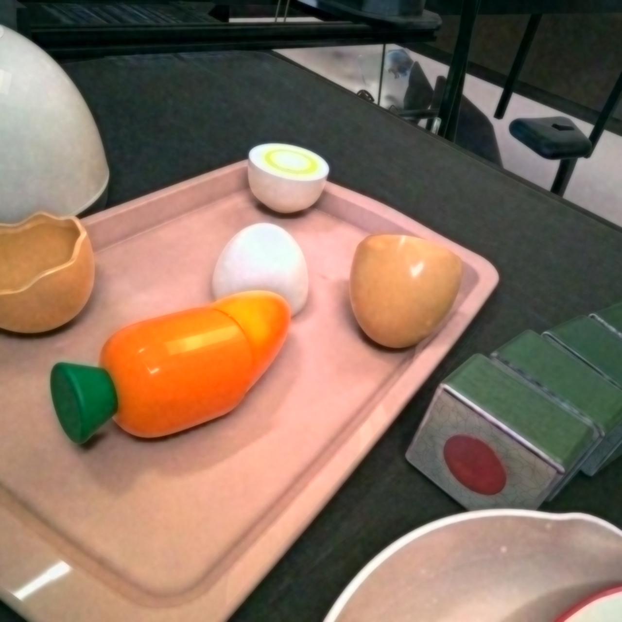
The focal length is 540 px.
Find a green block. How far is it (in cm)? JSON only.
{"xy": [482, 417], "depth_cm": 14.0}
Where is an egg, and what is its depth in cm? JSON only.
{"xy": [280, 176], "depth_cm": 24.6}
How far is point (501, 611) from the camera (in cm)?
13.1
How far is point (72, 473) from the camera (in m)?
0.145
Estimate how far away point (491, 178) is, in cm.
35.8
